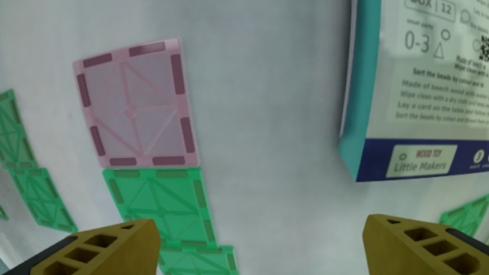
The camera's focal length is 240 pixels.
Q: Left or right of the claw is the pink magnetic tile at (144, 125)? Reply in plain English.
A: I'm going with left.
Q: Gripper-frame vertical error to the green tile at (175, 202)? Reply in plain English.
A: The up/down offset of the green tile at (175, 202) from the tool axis, in the gripper frame, is 2.7 cm down.
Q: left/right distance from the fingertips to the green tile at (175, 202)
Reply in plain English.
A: Around 5.7 cm left.
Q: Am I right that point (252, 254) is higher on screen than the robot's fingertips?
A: No.
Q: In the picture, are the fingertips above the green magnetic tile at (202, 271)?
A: Yes.
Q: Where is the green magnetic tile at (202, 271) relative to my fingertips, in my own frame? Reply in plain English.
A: Head 5.2 cm left, 10.9 cm down and 4.8 cm forward.
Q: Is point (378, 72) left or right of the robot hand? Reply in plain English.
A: Point (378, 72)? right.
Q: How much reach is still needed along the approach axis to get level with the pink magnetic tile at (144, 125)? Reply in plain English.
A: 4.8 cm from the fingertips.
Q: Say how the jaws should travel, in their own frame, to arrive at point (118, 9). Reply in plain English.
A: Using the gripper's own axes, the move from the fingertips to point (118, 9) is 7.8 cm left, 9.5 cm up and 5.4 cm forward.
